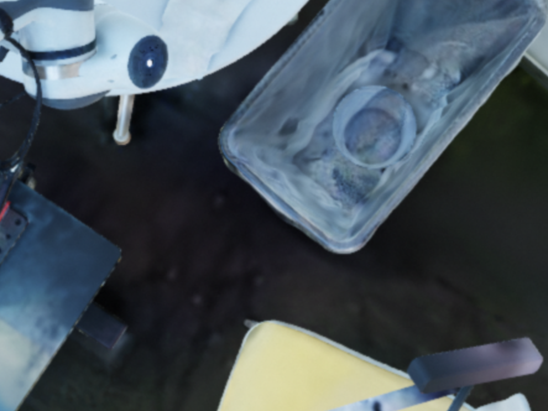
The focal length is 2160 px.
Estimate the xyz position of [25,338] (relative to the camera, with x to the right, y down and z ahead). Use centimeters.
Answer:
(-37.2, 19.9, 323.7)

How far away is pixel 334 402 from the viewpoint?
3347mm

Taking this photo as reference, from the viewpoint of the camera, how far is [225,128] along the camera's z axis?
3.42 metres

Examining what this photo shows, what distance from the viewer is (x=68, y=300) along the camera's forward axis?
3245mm

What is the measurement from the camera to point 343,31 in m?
3.59

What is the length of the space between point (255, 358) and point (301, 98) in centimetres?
55.4

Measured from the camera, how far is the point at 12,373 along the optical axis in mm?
3231

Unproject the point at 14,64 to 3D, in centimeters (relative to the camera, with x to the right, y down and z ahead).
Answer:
(-37.5, -20.3, 311.8)

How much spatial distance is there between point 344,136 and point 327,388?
2.398 feet

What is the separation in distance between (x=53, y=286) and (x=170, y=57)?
0.40m

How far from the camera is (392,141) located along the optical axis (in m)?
3.95

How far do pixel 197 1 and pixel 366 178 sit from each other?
0.92 metres

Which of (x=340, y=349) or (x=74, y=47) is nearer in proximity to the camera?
(x=74, y=47)

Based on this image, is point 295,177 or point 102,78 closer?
point 102,78

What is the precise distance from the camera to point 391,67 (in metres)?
3.96

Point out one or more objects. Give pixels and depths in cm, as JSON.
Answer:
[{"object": "round container", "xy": [390, 130], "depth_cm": 395.1}]

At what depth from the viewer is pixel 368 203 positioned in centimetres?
380.5

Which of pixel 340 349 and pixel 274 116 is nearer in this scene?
pixel 340 349
